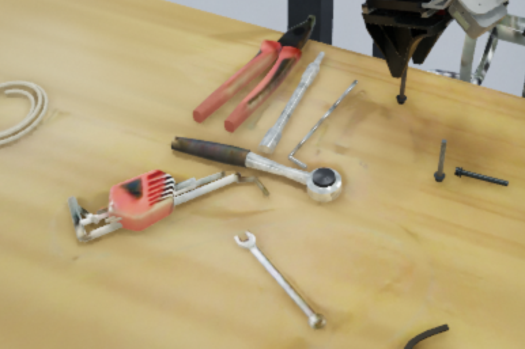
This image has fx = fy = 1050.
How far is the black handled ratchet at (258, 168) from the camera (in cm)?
114.0
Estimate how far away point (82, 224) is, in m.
1.027
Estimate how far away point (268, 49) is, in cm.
123.7
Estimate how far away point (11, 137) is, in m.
1.126
